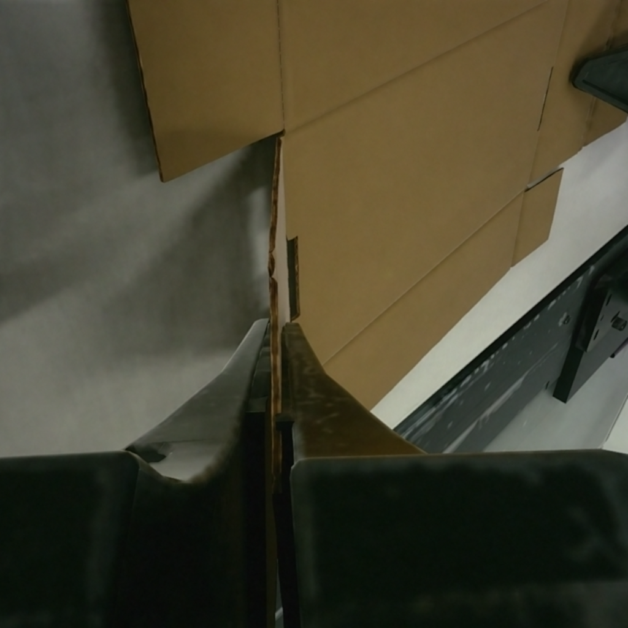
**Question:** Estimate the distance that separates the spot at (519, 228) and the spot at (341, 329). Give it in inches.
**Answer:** 6.1 in.

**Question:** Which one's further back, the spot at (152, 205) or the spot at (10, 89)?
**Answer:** The spot at (152, 205).

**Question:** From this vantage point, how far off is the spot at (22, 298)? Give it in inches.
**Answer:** 5.8 in.

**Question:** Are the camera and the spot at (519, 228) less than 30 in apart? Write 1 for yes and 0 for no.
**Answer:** 1

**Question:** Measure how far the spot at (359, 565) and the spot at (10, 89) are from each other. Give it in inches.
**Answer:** 4.9 in.

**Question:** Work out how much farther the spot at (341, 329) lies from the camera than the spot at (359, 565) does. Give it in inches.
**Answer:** 7.6 in.

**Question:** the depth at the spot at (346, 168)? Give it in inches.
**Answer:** 7.4 in.

